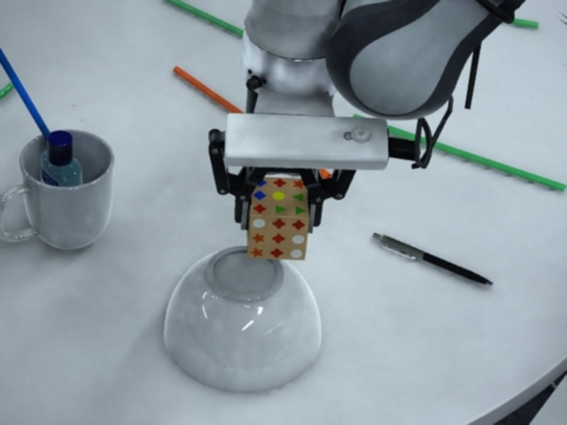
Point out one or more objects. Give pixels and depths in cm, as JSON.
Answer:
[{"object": "blue rod", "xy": [28, 102], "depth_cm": 167.3}, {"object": "patterned cube", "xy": [283, 221], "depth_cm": 152.1}, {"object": "green stick", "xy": [229, 27], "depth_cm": 200.3}, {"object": "white mug", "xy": [70, 220], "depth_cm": 166.2}, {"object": "pen", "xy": [393, 243], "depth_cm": 173.1}, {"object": "white bowl", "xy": [241, 333], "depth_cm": 155.1}]

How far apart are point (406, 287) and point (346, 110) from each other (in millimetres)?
289

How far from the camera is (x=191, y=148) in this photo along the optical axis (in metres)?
1.84

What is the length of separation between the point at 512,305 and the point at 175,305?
1.120 ft

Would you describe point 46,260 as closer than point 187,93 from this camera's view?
Yes

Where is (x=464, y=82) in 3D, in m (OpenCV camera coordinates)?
(0.209, -0.150, 1.957)

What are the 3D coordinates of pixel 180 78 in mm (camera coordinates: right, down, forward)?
(-118, -153, 1935)

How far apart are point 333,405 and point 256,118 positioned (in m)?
0.33

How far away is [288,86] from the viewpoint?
54.86 inches

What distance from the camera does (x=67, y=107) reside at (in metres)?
1.88

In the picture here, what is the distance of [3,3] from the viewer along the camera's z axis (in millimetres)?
2029

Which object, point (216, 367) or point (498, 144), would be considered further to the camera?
point (498, 144)

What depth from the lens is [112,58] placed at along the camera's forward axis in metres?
1.96

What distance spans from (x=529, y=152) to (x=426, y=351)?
0.34 meters

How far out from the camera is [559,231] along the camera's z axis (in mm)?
1770

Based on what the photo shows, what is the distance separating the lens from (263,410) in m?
1.56

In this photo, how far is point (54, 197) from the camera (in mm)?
1640
